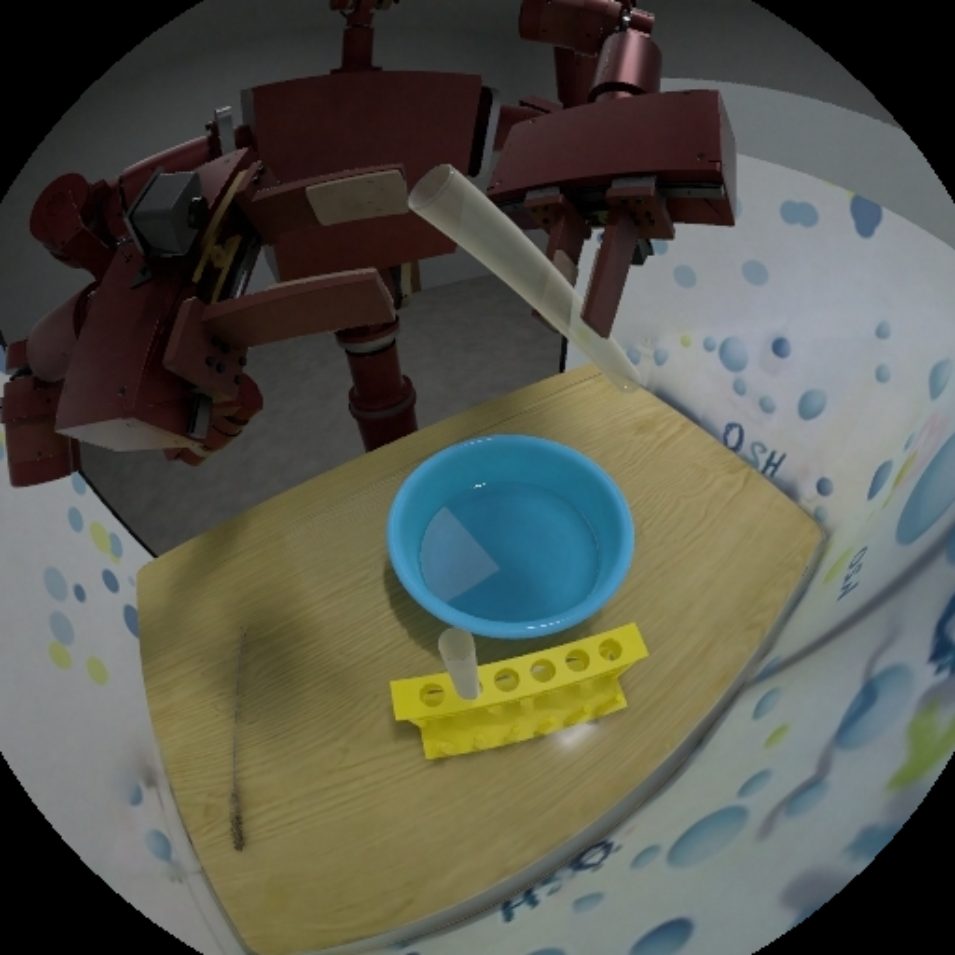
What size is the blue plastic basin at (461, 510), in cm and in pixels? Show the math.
Physical size ≈ 26.1 cm
Edge pixels: (386, 536), (633, 536)
Size in the image = 633 - 386 = 247 px
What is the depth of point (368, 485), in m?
0.556
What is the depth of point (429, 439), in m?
0.625
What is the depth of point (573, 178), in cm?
14.9
